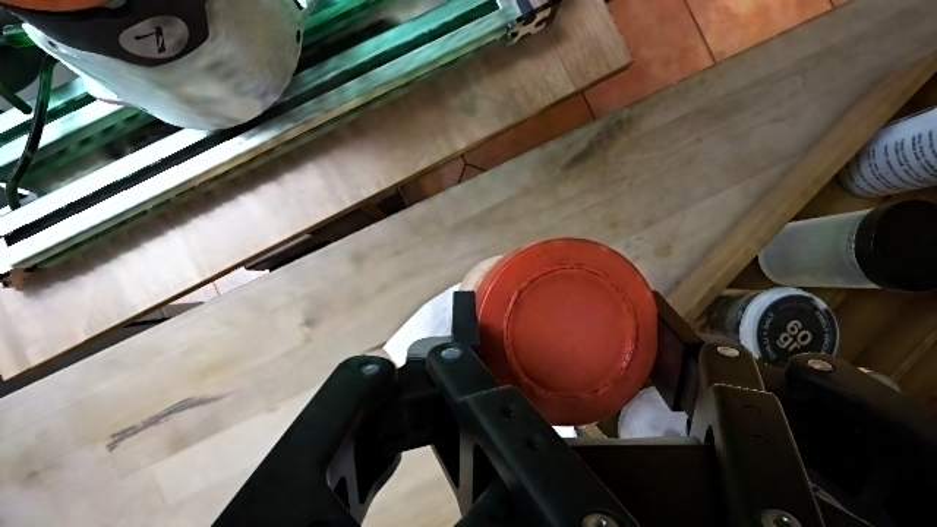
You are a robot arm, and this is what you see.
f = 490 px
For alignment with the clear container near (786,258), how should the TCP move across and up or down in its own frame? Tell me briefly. The gripper should go 194 millimeters right and 41 millimeters down.
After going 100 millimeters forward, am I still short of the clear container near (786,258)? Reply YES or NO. YES
